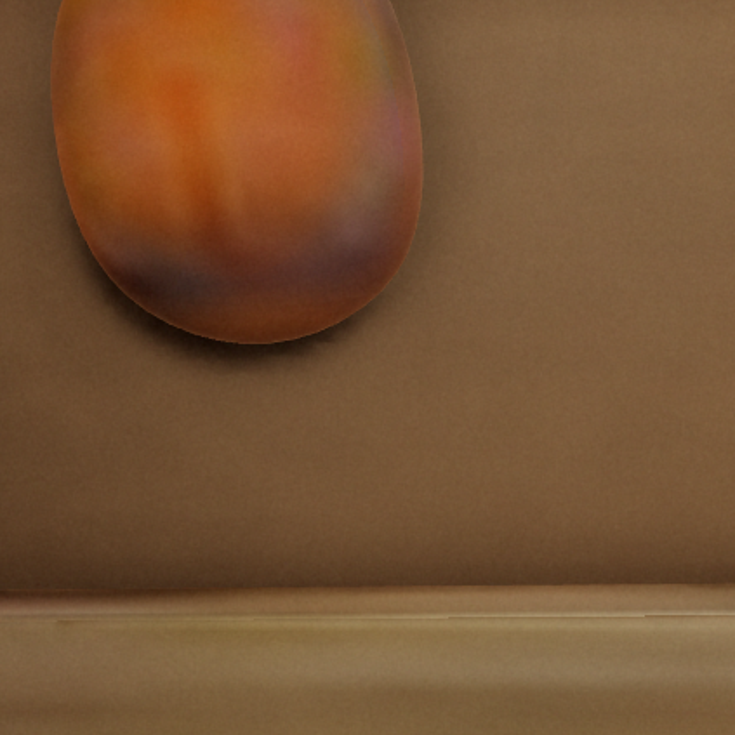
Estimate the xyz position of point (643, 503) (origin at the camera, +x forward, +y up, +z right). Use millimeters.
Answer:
(206, -27, 55)

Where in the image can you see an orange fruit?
(214, 98)

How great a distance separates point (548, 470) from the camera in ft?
0.674

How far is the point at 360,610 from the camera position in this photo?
0.326 feet

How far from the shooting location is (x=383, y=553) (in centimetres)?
20.8

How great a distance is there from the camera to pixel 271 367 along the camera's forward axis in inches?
8.06

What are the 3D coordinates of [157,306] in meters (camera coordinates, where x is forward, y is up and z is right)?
(0.174, 0.010, -0.035)

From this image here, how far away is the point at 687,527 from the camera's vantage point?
0.676 ft

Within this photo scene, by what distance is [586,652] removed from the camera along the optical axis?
97 mm

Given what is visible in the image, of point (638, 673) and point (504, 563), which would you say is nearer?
point (638, 673)

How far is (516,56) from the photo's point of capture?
19.7 centimetres

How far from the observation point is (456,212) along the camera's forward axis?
0.200m

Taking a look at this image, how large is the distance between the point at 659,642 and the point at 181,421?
5.03 inches

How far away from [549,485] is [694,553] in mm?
33

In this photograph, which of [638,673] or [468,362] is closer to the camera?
[638,673]

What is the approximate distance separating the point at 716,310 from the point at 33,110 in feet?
0.447

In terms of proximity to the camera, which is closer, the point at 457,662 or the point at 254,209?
the point at 457,662

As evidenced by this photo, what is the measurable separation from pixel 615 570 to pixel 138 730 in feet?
0.427
